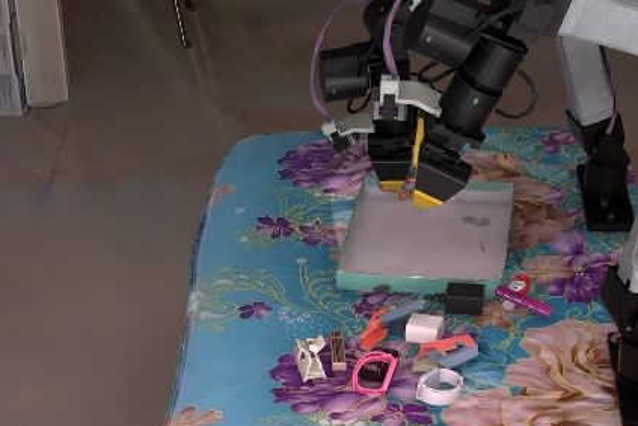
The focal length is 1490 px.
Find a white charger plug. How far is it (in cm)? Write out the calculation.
Pixel: (427, 324)
Edge pixels: (402, 326), (443, 331)
Size in pixels = √((443 − 402)² + (331 − 326)²) = 41 px
Actual size ≈ 5.4 cm
Depth = focal length × actual size ÷ size in pixels = 1490 × 5.4 ÷ 41 = 196.2 cm
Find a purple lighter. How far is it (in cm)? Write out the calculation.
Pixel: (512, 293)
Edge pixels: (496, 289), (551, 313)
Size in pixels = √((551 − 496)² + (313 − 289)²) = 60 px
Actual size ≈ 8.1 cm
Depth = focal length × actual size ÷ size in pixels = 1490 × 8.1 ÷ 60 = 201.2 cm
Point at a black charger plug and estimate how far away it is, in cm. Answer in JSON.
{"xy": [468, 302], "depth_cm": 203.2}
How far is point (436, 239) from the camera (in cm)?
222.5
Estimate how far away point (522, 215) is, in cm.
227.6
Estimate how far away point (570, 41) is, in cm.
211.8
